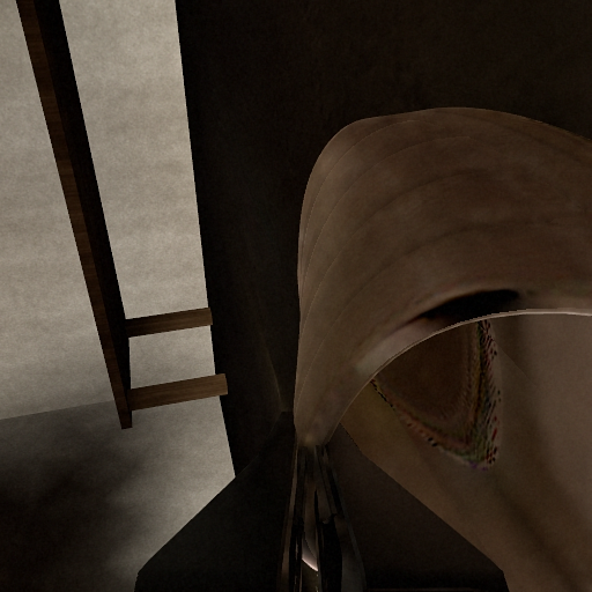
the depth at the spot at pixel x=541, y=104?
22.9 cm
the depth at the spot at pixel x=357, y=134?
18.8 cm
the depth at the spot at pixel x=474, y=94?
27.4 cm
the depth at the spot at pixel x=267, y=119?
75.7 cm
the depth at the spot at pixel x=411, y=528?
9.8 cm
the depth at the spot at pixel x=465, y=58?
27.7 cm
